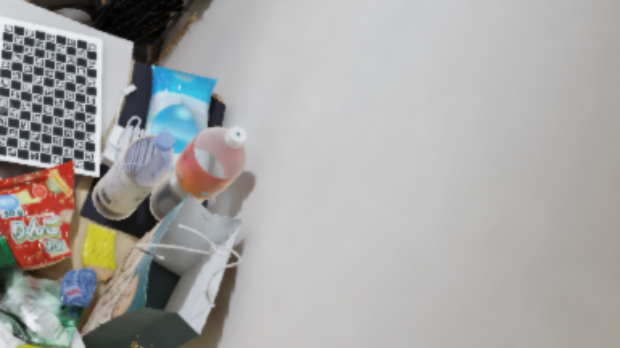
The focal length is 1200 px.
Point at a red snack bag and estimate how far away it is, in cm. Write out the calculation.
Location: (44, 197)
Opposite edges: (30, 172), (55, 262)
Apparent size = √((55 − 30)² + (262 − 172)²) = 93 px
True size ≈ 15.9 cm
Depth = focal length × true size ÷ apparent size = 1200 × 15.9 ÷ 93 = 205.2 cm
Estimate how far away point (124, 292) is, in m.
1.902
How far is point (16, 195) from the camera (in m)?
2.009
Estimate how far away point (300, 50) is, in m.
2.025
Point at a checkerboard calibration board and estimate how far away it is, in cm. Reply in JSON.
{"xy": [36, 74], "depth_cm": 214.9}
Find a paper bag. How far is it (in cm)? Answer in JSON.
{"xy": [169, 255], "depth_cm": 205.4}
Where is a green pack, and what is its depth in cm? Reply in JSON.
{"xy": [53, 321], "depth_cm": 195.4}
